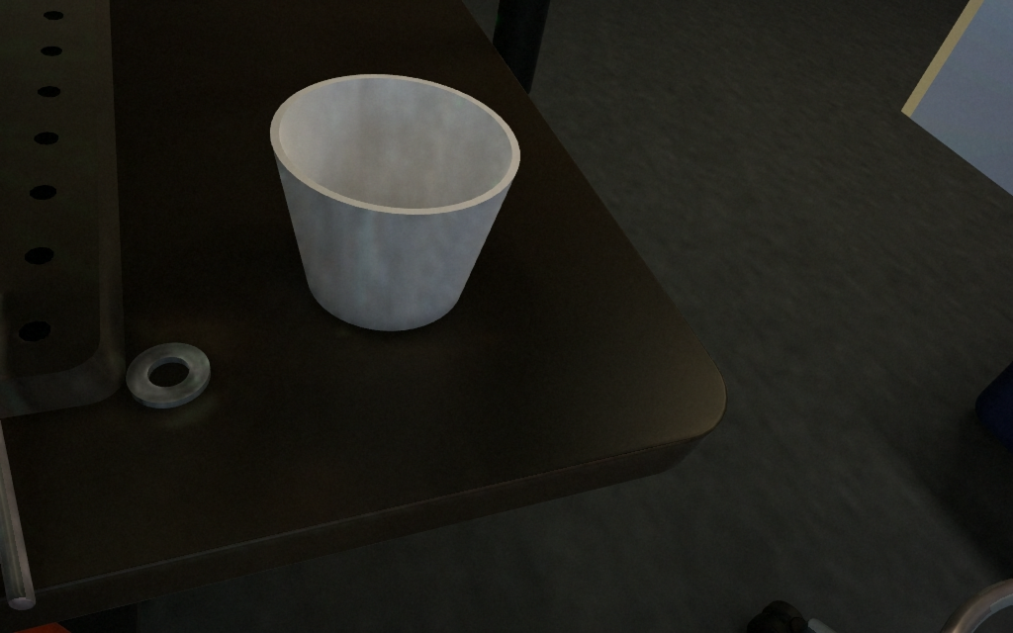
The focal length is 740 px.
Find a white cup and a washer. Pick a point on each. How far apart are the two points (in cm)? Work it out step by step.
White cup: pixel (414, 239), depth ≈ 16.7 cm
Washer: pixel (168, 353), depth ≈ 17.5 cm
Offset in the image plane ≈ 6.5 cm
Depth offset = 17.5 - 16.7 = 0.8 cm
Total distance = sqrt(offset in the image plane^2 + depth offset^2) = sqrt(6.5^2 + 0.8^2) = 6.5 cm
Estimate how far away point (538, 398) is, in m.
0.190
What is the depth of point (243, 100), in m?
0.259
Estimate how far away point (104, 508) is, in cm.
14.9
